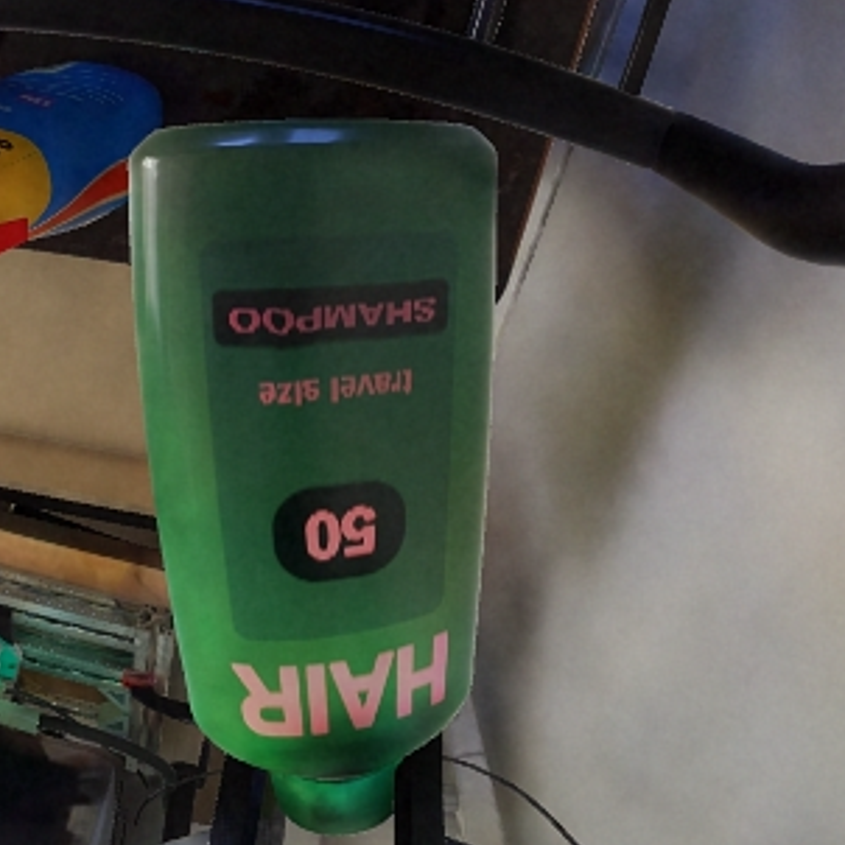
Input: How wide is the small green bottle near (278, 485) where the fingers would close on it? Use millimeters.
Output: about 39 millimetres
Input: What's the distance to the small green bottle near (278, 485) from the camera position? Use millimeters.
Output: about 76 millimetres
